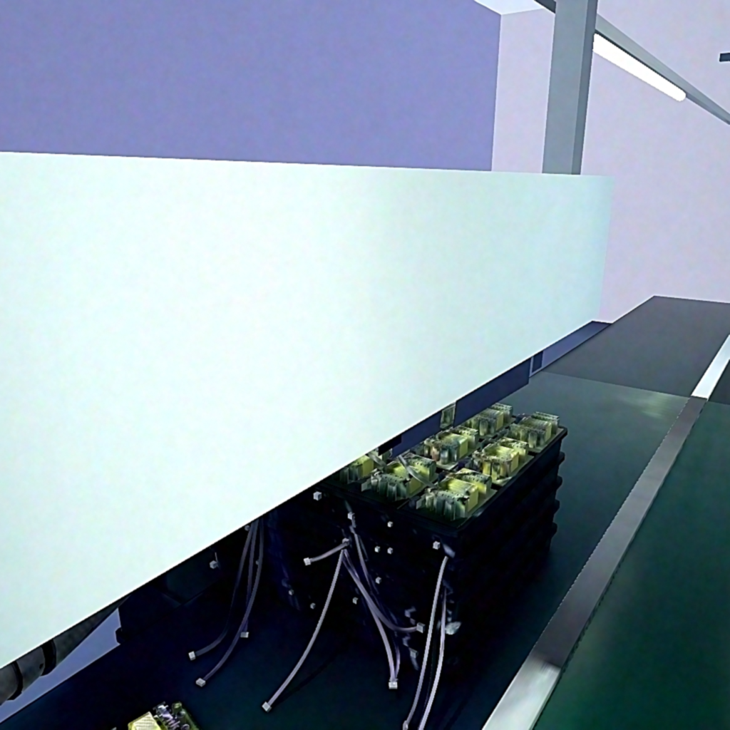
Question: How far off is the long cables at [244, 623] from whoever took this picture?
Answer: 78.6 cm.

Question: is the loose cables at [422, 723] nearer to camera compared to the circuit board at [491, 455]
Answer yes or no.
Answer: Yes.

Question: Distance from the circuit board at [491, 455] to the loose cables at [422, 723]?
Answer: 31.8 cm.

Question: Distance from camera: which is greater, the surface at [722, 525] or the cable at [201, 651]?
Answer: The surface at [722, 525].

